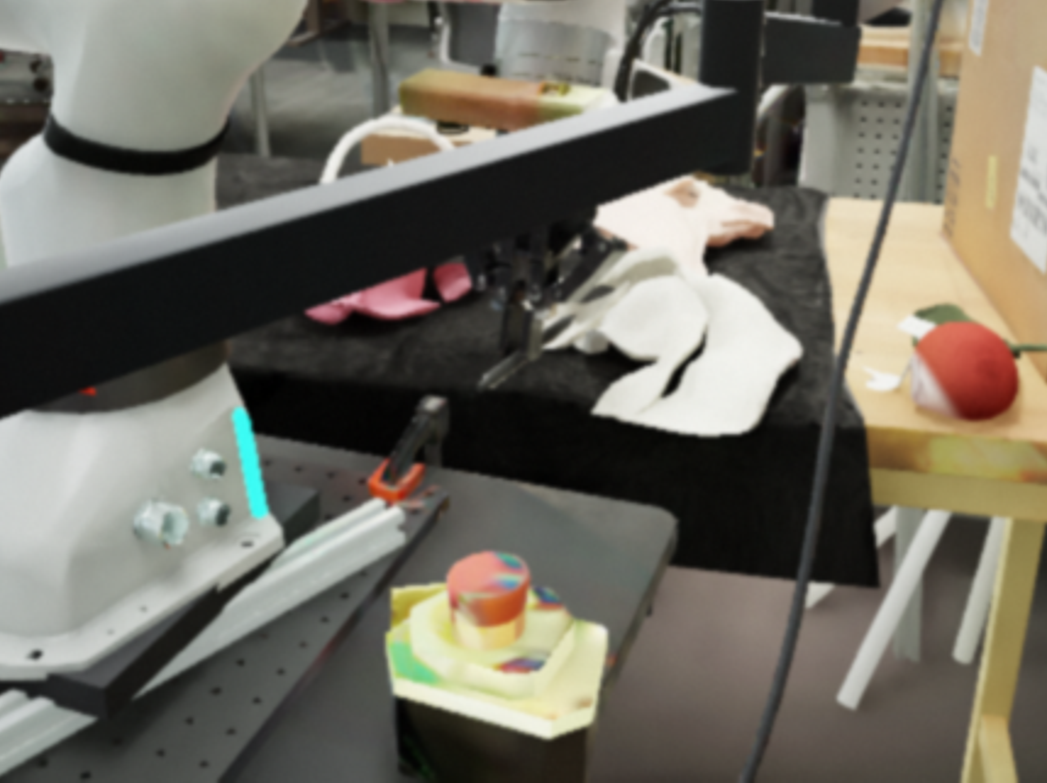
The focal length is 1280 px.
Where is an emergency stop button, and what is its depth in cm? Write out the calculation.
Location: (469, 642)
Edge pixels: (388, 667), (602, 667)
Size in pixels = 602 - 388 = 214 px
Actual size ≈ 10.7 cm
Distance = focal length · actual size / size in pixels = 1280 · 10.7 / 214 = 64.0 cm
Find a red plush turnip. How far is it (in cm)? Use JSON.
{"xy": [953, 354], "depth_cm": 96.7}
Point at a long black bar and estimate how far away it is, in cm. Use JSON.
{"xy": [45, 347], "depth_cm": 27.9}
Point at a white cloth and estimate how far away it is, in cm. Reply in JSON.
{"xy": [745, 328], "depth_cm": 104.1}
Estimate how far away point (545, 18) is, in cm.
83.4
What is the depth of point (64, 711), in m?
0.656
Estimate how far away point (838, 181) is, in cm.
208.4
